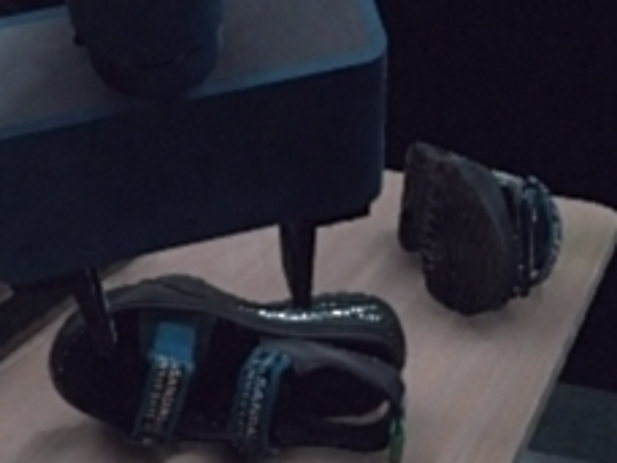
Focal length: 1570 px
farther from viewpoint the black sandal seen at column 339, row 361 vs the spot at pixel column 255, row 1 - the black sandal seen at column 339, row 361
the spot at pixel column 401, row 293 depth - 1001 mm
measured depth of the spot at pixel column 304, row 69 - 497 mm
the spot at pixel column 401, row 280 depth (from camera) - 1025 mm
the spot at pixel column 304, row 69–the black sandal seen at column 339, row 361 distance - 286 mm
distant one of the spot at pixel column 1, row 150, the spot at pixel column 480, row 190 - the spot at pixel column 480, row 190
